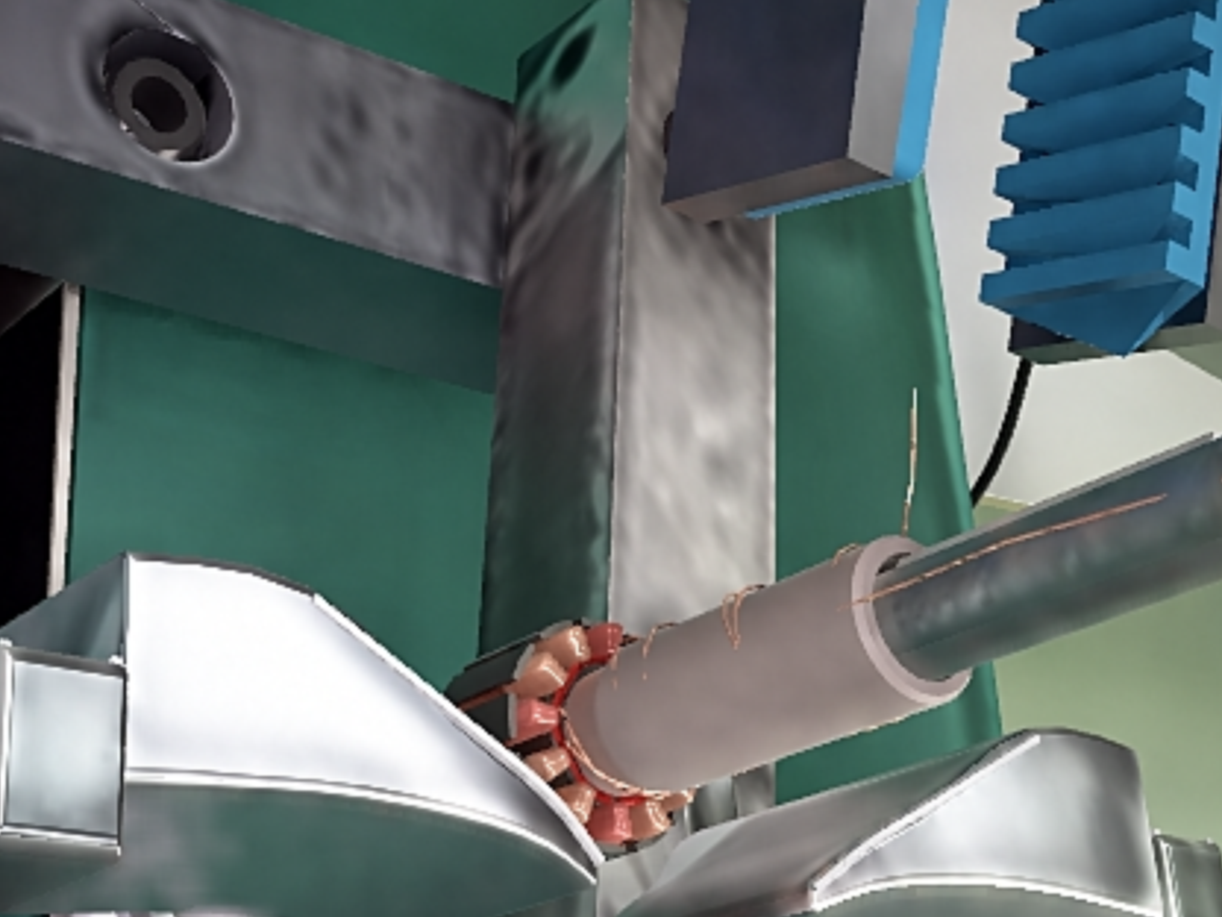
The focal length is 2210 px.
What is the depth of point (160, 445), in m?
0.29
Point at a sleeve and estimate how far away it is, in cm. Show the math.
Position in the image: (735, 712)
Endpoints: (729, 603), (788, 755)
Size in the image = √((788 − 729)² + (755 − 603)²) = 163 px
Real size ≈ 1.1 cm
Depth = focal length × real size / size in the image = 2210 × 1.1 / 163 = 14.9 cm
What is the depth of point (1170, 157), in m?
0.14
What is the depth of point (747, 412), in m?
0.25
